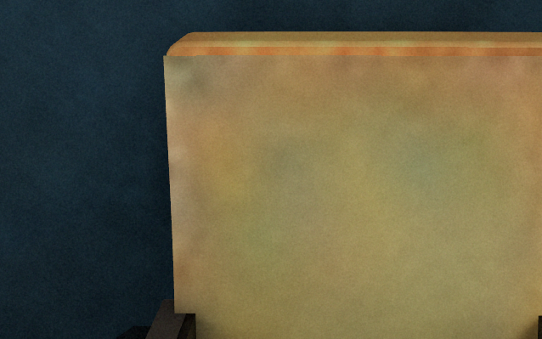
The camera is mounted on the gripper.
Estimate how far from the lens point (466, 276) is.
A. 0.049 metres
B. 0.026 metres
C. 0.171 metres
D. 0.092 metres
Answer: C
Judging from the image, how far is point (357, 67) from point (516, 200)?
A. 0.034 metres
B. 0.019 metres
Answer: A
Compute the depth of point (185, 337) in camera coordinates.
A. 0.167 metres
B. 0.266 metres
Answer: A
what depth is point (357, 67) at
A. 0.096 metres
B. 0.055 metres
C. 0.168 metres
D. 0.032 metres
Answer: C
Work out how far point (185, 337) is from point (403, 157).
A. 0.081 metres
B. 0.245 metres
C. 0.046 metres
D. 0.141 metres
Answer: C
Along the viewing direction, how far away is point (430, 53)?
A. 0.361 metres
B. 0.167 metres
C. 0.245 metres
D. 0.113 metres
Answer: B
